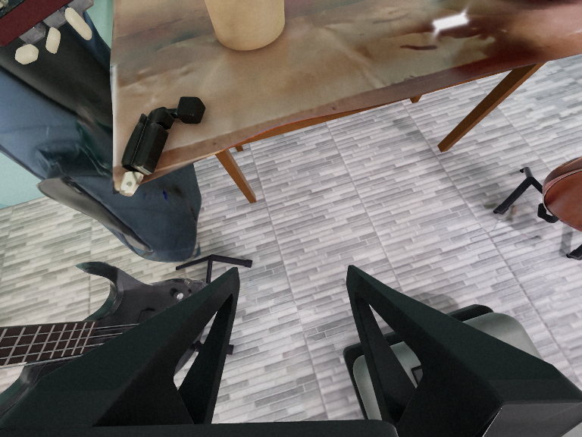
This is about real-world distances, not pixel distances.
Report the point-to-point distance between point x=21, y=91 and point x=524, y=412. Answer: roughly 637 millimetres
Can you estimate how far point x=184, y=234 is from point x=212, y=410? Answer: roughly 778 millimetres
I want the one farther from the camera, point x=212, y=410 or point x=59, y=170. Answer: point x=59, y=170
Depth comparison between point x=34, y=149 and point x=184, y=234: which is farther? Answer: point x=184, y=234
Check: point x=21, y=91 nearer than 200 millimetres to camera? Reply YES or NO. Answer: NO
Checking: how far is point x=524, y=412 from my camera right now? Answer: roughly 36 millimetres
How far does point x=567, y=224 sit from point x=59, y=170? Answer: roughly 1424 millimetres
